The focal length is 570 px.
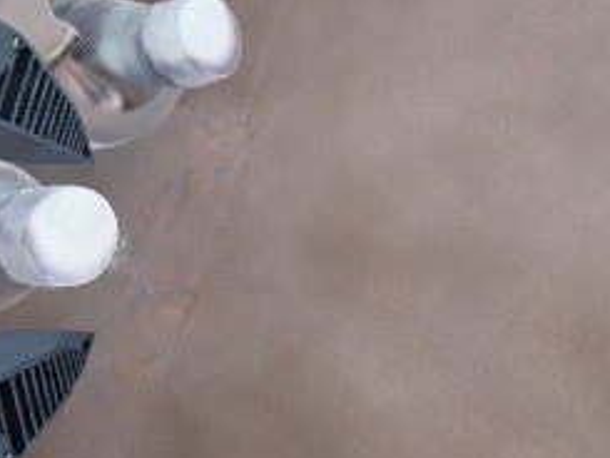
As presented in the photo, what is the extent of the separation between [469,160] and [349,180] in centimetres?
4.3

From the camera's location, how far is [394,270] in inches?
7.01

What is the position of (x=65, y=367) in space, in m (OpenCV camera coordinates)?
(-0.065, 0.038, 0.154)

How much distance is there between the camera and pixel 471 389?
0.146m

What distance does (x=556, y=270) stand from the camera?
5.98 inches

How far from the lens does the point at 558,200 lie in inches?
6.36

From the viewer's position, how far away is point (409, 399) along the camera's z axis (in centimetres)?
15.3

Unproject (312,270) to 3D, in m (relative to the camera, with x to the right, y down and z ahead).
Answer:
(0.003, 0.014, 0.195)

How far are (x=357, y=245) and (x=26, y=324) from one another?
175 millimetres

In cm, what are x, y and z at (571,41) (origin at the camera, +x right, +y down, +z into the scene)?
(8.5, -6.0, 18.5)

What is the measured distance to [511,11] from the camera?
0.673ft

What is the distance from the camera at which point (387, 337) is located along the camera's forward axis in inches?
6.57

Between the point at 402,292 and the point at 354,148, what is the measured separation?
6.5 cm

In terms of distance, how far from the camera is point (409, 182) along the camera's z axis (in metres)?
0.192

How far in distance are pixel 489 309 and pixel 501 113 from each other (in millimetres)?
68

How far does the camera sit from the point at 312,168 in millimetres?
221

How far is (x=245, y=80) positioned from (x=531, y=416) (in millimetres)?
198

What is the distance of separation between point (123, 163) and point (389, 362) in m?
0.195
